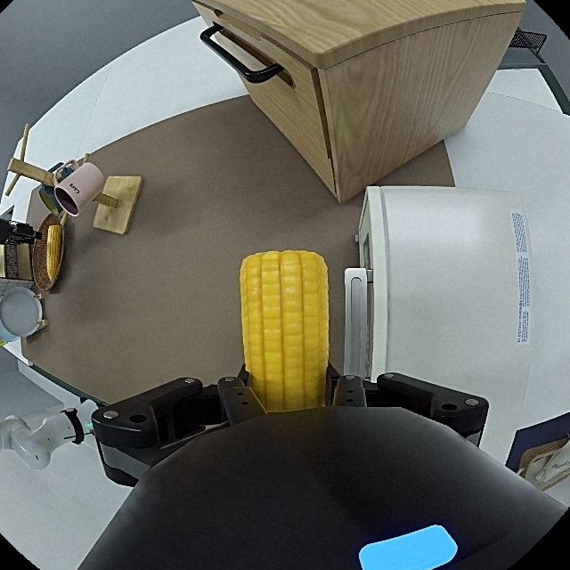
[request] What distance is there between the wooden mug rack located at (110, 199) and the pink mug located at (74, 186)?
[A] 174 mm [B] 86 mm [C] 42 mm
[reply] [A] 174 mm
[request] in the picture how much farther away the light grey plate located at (20, 309) is than the pink mug located at (74, 186)
[A] 215 mm [B] 328 mm
[reply] [A] 215 mm
[request] Say whether pixel (82, 371) sits closer to the lens than the wooden drawer cabinet located at (377, 42) does.
[A] Yes [B] No
[reply] [B] No
[request] From the camera's point of view, is pixel (50, 215) or the wooden mug rack located at (110, 199) farther away?
[A] pixel (50, 215) [B] the wooden mug rack located at (110, 199)
[reply] [A] pixel (50, 215)
[request] Give me the depth of pixel (175, 421).
[A] 46 mm [B] 199 mm [C] 22 mm [D] 96 mm
[reply] [D] 96 mm
[request] I need the depth offset of pixel (166, 164) relative to pixel (517, 183), please.
[A] 281 mm [B] 439 mm [C] 180 mm
[reply] [C] 180 mm
[request] distance camera pixel (455, 121)
[A] 341 mm [B] 209 mm
[reply] [A] 341 mm
[request] Let me check the distance from the light grey plate located at (20, 309) to pixel (50, 215).
[A] 358 mm [B] 214 mm
[reply] [A] 358 mm
